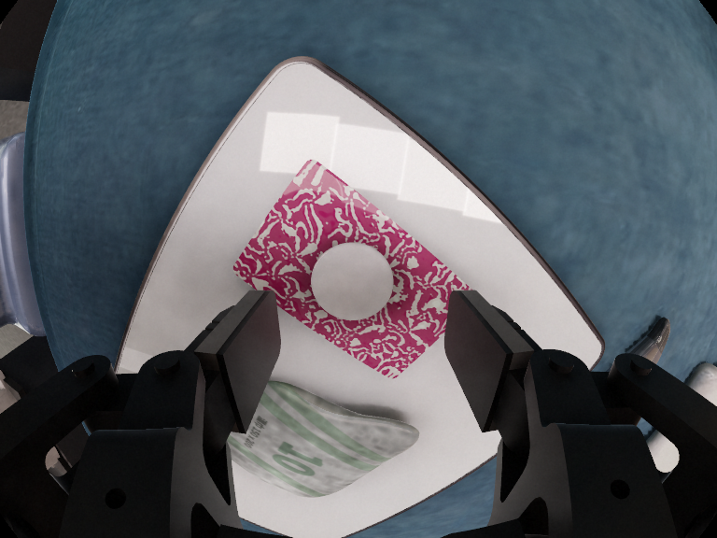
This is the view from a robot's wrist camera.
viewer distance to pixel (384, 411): 14cm
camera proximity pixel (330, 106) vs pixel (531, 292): pixel (330, 106)
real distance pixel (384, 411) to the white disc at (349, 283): 8cm
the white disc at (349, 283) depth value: 10cm
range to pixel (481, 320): 6cm
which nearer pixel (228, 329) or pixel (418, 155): pixel (228, 329)
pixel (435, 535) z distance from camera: 20cm
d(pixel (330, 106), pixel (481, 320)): 9cm
